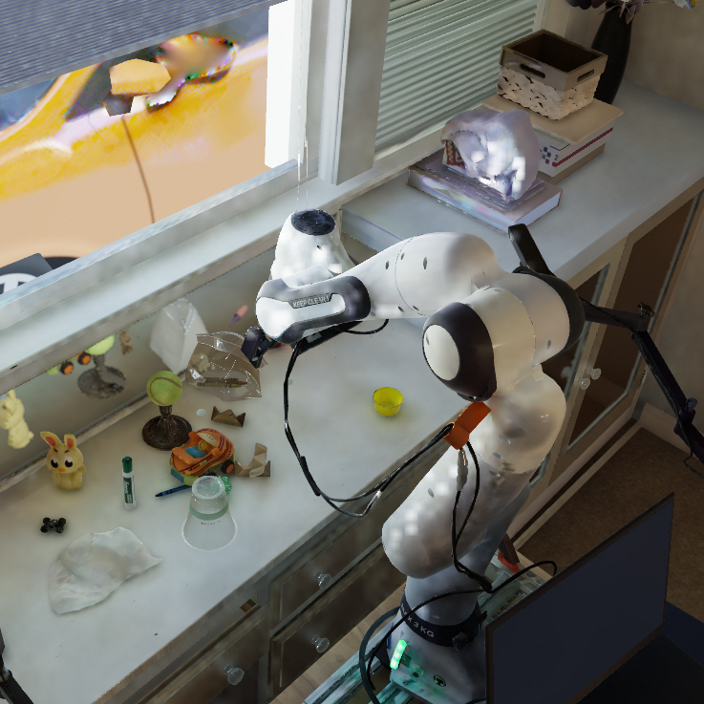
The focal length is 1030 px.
### Let me know the depth of the thick book at (x=516, y=216). (in centimeters) Just the number.
214

### Let me know the depth of the drawer at (x=294, y=645). (in centimeters) Just the number.
200

### Let me know the depth of the tennis ball at (x=164, y=386). (in centimeters) Just the number.
184

### Let me know the depth of the white crumpled sheet at (x=108, y=563). (in centimeters) Just the number.
167

### Let me know the depth of the basket at (x=561, y=63). (in centimeters) Just the number.
241

### Let me know the depth of the clear plastic bag at (x=220, y=373). (in centimeters) Just the number.
200

### distance camera point (x=638, y=172)
(in centimeters) Just the number.
243

### When you look at this picture and think about how far things are from the camera, which would you say is nearer, point (x=456, y=411) or point (x=440, y=299)?
point (x=440, y=299)

